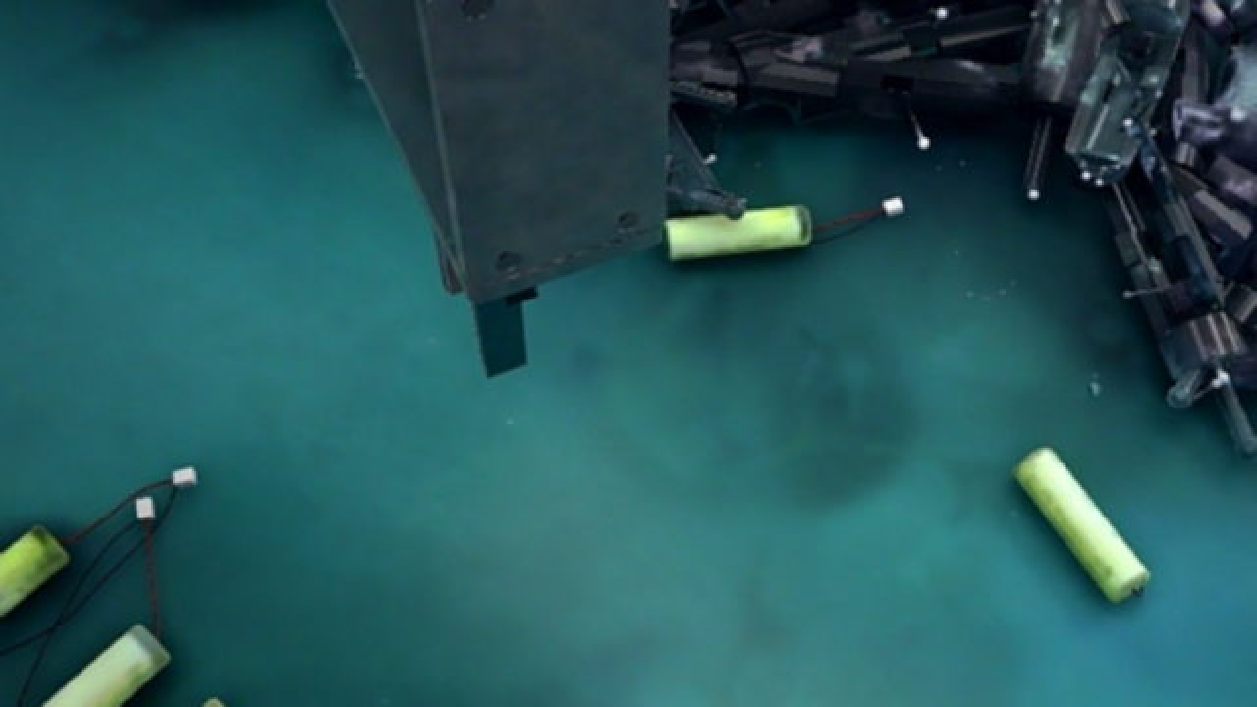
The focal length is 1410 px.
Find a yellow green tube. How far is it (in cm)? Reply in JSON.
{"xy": [1085, 533], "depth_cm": 44.1}
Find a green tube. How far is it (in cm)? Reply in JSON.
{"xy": [727, 240], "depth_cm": 49.9}
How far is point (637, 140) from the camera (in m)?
0.264
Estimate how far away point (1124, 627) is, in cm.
43.9
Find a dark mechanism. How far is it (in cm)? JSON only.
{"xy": [961, 38], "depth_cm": 53.2}
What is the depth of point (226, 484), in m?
0.452
